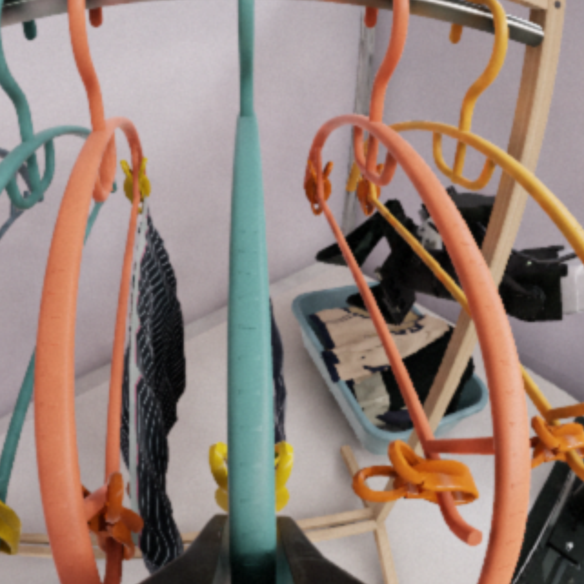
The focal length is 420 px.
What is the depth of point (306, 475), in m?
0.58
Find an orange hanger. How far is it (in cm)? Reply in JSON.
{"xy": [66, 250], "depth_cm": 11.0}
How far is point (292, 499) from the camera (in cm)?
54.8
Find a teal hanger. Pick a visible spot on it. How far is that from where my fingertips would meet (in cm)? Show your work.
Where the fingertips would meet: at (253, 511), depth: about 10.6 cm
Teal hanger: at (251, 277), depth: about 10.3 cm
Ahead = object depth - fingertip depth = 10.3 - 10.6 = -0.3 cm
Right of the fingertips: about 0.0 cm
Down from the fingertips: about -6.2 cm
Straight-line distance = sqrt(ahead^2 + right^2 + down^2) = sqrt((-0.3)^2 + 0.0^2 + (-6.2)^2) = 6.2 cm
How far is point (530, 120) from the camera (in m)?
0.18
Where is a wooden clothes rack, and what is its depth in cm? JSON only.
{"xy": [541, 57], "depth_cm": 15.9}
